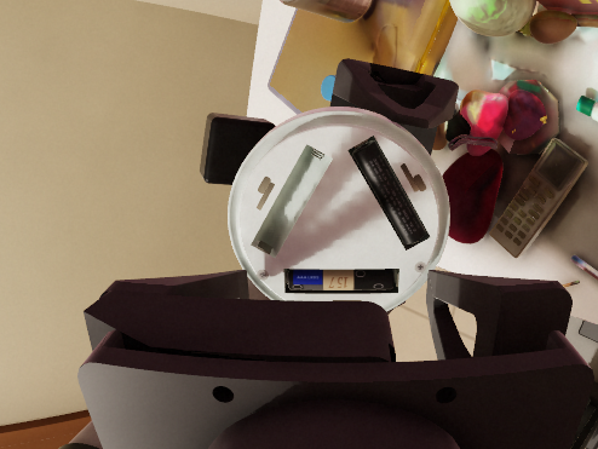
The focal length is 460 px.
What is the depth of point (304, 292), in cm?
18.8
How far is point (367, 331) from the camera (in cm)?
8.7
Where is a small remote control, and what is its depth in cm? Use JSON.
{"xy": [561, 176], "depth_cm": 44.5}
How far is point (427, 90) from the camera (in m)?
0.236
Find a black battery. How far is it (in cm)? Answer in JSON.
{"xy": [381, 281], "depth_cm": 18.4}
